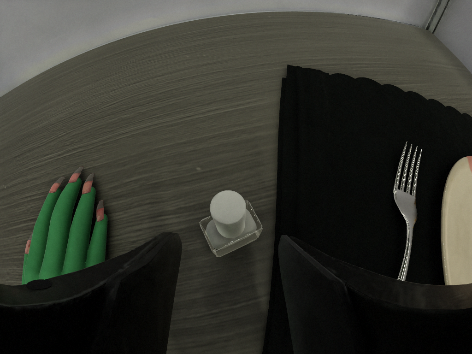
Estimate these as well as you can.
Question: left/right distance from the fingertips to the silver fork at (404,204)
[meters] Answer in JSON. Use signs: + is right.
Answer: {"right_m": 0.138}

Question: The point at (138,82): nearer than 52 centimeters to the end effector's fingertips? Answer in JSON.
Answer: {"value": true}

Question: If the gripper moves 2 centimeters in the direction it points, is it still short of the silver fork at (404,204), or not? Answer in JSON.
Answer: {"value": true}

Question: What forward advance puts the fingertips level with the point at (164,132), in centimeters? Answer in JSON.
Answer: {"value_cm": 11.5}

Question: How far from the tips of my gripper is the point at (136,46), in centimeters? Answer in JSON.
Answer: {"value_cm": 30.2}

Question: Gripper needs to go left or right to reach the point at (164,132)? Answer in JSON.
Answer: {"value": "left"}

